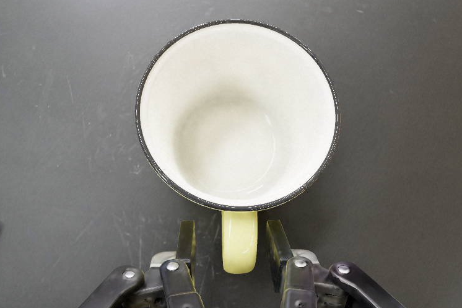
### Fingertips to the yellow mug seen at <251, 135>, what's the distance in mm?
77

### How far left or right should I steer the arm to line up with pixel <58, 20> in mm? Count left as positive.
151

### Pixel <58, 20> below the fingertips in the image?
no

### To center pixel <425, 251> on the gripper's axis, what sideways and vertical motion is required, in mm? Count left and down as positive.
(-162, 37)

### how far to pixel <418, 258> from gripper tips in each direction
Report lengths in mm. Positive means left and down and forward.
(-155, 42, 17)

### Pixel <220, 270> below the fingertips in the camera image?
yes

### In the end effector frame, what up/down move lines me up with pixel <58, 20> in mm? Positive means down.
-138

